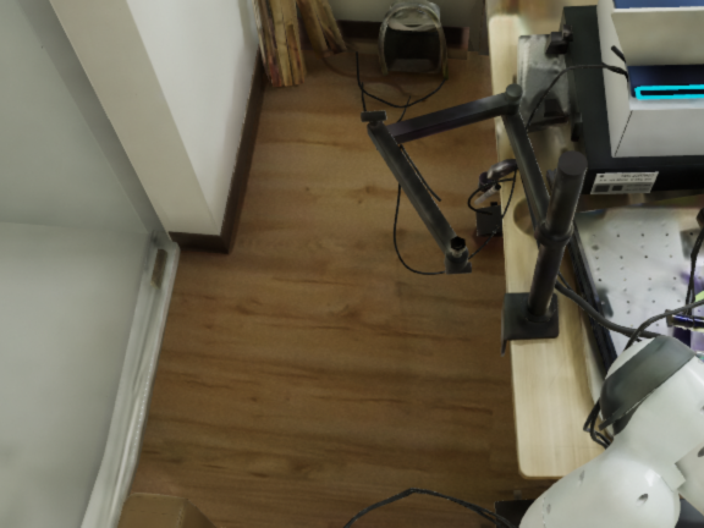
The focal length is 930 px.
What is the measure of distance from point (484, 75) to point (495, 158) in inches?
11.24

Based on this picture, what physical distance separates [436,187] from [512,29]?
82.9cm

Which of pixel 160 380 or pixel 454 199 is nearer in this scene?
pixel 160 380

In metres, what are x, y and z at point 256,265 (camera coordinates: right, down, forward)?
(-0.254, 0.005, 2.467)

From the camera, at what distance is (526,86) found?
165.8 cm

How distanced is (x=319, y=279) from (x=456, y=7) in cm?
85.1

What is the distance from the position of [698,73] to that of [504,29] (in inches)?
18.22

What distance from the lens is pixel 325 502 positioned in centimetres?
218.3

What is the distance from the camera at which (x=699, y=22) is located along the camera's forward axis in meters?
1.299

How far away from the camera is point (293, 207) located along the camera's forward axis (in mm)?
2539

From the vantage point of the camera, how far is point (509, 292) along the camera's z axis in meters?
1.512

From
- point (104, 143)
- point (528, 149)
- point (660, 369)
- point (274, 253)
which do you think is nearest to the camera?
point (660, 369)

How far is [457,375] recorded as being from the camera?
230.1cm

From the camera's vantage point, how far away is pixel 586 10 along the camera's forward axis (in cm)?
165.8

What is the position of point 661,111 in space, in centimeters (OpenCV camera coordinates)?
(46.8, -23.0, 139.8)

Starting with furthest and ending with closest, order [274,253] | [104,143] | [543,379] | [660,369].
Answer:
[274,253] > [104,143] > [543,379] > [660,369]

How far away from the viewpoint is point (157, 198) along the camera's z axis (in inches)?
88.99

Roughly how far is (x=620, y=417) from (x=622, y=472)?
0.181 ft

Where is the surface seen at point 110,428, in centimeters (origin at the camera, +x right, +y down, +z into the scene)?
(-57.9, 39.4, 224.4)

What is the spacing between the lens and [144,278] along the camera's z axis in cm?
241.5

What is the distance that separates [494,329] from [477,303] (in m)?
0.082

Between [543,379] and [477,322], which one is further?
[477,322]

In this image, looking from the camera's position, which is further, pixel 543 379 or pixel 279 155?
pixel 279 155
